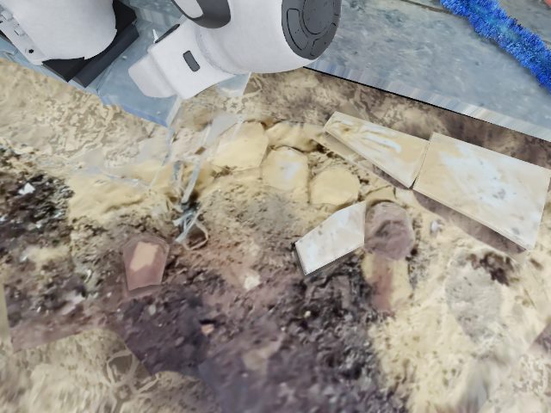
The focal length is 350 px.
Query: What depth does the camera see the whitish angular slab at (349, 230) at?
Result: Estimated at 25.1 inches.
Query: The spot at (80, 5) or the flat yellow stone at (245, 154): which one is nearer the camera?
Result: The spot at (80, 5) is in front.
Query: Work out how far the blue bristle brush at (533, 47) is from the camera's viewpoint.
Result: About 24.9 inches from the camera.
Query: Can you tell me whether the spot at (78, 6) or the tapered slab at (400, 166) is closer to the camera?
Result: The spot at (78, 6).
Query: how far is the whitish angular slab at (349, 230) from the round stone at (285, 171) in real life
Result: 6.5 inches
